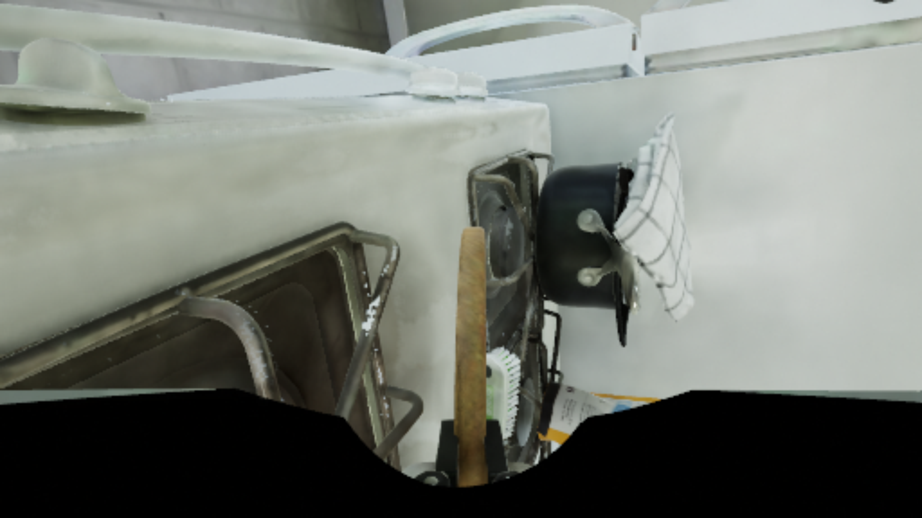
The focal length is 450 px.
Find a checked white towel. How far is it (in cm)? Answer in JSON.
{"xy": [658, 223], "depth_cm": 40.6}
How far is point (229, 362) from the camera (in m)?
0.212
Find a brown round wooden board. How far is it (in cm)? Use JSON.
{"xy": [469, 437], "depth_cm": 16.7}
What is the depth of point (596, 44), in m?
0.617
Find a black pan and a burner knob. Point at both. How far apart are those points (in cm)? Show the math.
Black pan: at (593, 258), depth ≈ 44.9 cm
Burner knob: at (78, 90), depth ≈ 17.1 cm
Gap in the image plane ≈ 28.2 cm
Depth gap = 44.9 - 17.1 = 27.8 cm
Distance = √(gap in the image plane² + depth gap²) = √(28.2² + 27.8²) = 39.6 cm
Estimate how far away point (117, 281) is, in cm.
14.9
